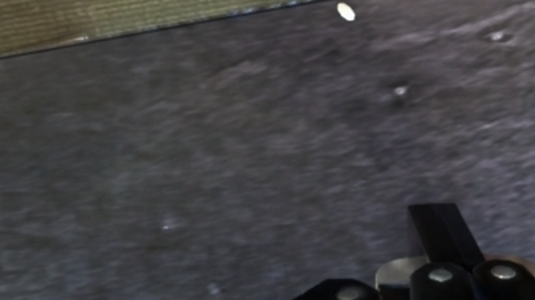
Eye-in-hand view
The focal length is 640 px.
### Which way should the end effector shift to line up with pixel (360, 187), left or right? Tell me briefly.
From what I can see, left.

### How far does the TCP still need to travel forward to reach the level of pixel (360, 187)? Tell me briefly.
I'd say 1.0 inches.

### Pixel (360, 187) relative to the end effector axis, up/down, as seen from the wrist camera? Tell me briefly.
A correction of 0.2 inches up.

